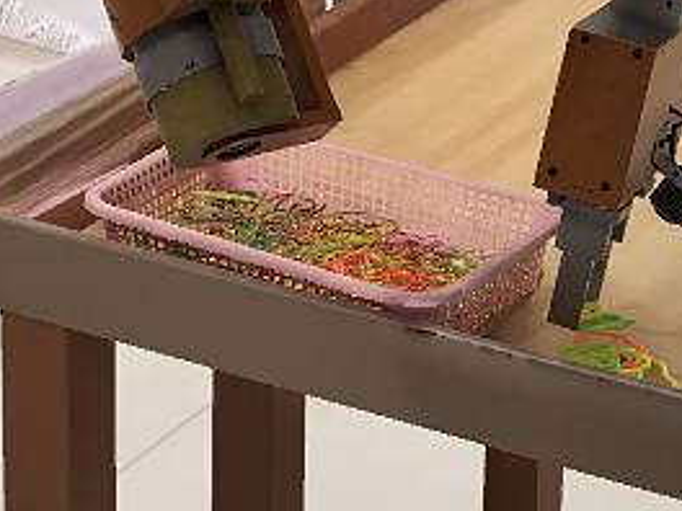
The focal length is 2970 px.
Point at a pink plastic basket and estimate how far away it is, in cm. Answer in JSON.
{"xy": [499, 264], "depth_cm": 153.6}
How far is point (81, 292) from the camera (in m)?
1.605
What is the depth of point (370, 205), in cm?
167.4
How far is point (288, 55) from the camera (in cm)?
130.6
